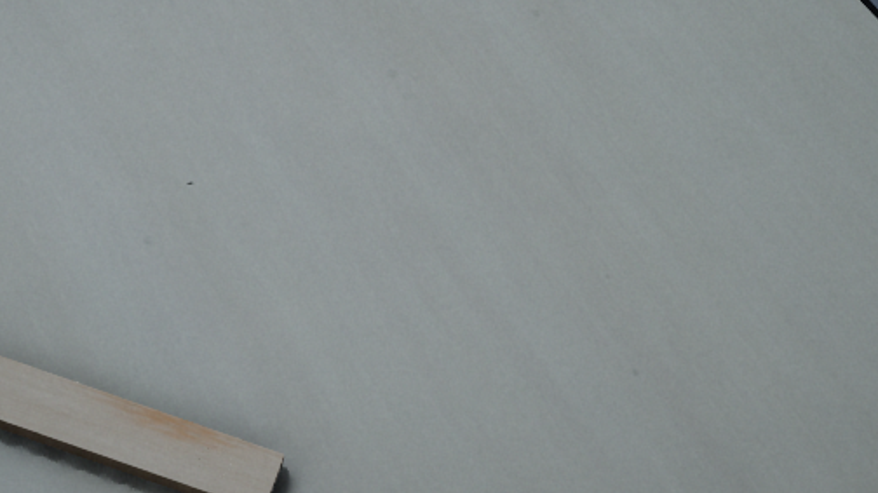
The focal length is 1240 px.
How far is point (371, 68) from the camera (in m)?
0.43
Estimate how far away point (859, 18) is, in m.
0.48
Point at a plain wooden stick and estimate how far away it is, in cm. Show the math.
Pixel: (175, 455)
Edges: (79, 456), (102, 390)
Apparent size = sqrt((102 - 79)**2 + (456 - 390)**2) = 70 px
Physical size ~ 1.9 cm
Distance from the camera = focal length * physical size / apparent size = 1240 * 1.9 / 70 = 33.7 cm
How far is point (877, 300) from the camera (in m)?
0.41
